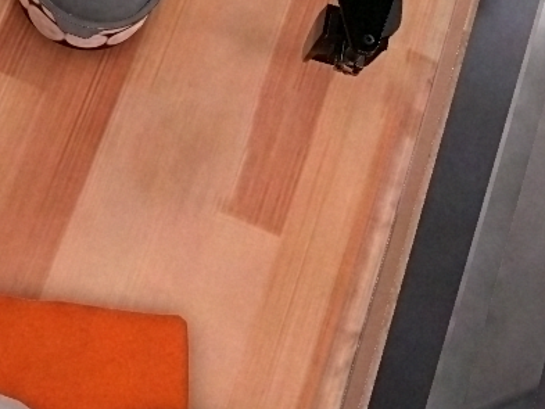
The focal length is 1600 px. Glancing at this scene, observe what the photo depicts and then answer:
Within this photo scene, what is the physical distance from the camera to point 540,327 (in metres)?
1.024

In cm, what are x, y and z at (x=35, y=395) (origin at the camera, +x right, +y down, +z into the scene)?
(-9.9, 8.0, 67.2)

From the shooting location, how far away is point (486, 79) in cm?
142.1

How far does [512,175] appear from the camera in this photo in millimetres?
1176

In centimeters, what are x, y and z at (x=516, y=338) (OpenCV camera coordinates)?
(16.1, 8.8, 105.6)

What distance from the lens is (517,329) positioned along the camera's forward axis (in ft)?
3.481

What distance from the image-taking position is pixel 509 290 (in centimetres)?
110.7

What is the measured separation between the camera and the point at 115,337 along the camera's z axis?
689 millimetres

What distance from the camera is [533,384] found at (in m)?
0.997

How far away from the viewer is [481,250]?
1.149 meters

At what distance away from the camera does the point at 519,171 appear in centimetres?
117.9

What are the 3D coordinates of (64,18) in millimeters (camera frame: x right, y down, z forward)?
(-91, -82, 703)
